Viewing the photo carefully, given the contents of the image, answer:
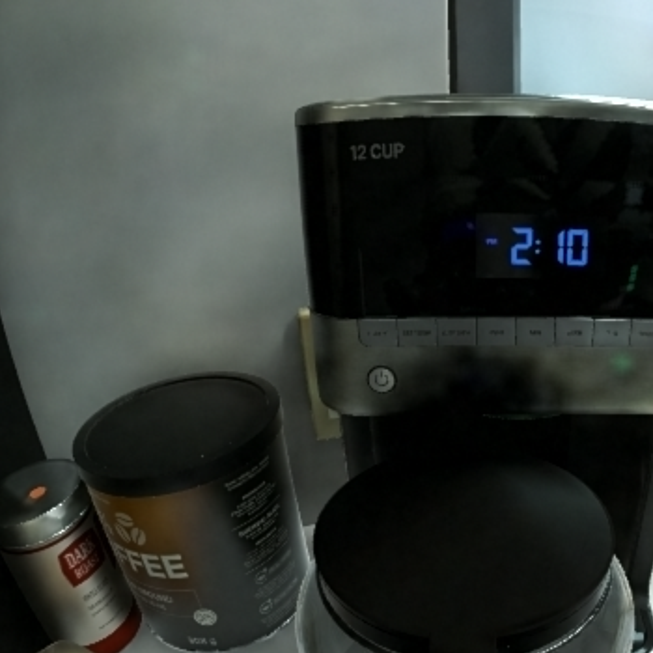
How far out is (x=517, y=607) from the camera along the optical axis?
0.530ft

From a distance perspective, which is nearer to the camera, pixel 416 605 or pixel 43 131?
pixel 416 605

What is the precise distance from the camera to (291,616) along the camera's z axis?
1.399 feet

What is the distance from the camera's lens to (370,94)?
1.570ft

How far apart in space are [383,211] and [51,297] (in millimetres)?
395

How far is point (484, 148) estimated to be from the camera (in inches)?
8.25

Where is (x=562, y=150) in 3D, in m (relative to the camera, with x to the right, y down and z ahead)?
(0.085, -0.070, 0.202)

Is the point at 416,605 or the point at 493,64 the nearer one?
the point at 416,605

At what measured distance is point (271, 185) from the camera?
49.7cm

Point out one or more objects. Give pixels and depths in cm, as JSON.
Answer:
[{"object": "coffee canister", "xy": [222, 532], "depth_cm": 37.4}]

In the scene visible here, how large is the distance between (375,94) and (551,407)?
344 mm

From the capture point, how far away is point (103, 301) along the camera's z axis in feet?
1.685

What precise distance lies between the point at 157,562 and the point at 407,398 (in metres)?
0.237

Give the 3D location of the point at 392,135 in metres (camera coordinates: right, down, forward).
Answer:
(0.022, -0.073, 0.216)

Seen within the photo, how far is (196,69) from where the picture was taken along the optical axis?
0.461 m

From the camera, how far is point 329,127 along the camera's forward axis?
222mm

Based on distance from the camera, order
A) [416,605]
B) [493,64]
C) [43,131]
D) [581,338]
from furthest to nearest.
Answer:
[493,64] → [43,131] → [581,338] → [416,605]
